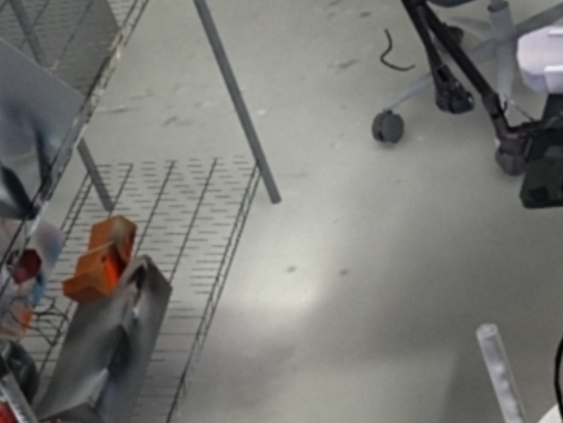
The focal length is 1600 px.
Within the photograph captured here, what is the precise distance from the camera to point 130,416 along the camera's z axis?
2.93 m

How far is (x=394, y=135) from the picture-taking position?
3711 millimetres

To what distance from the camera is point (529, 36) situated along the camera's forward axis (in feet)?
8.21

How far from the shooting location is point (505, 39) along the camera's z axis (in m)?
3.62

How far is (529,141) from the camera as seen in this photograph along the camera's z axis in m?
2.34

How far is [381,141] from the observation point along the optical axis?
373.3 cm

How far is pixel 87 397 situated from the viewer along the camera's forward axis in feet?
9.17
